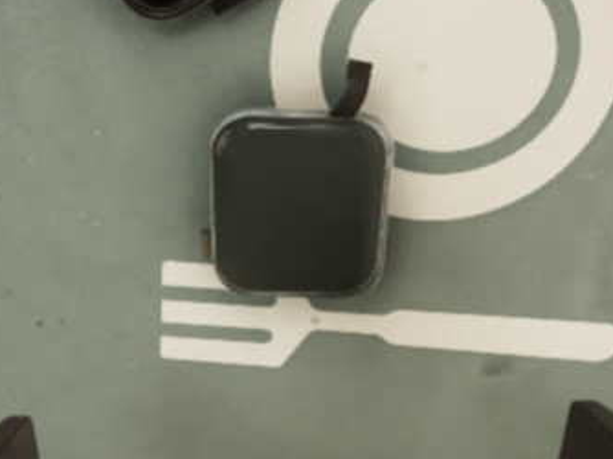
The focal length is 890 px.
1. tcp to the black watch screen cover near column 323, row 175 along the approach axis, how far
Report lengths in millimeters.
79 mm
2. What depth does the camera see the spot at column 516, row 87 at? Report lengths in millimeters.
186 mm
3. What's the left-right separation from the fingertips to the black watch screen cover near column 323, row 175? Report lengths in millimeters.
right 8 mm
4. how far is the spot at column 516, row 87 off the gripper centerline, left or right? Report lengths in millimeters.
right 48 mm
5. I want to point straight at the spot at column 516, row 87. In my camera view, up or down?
up
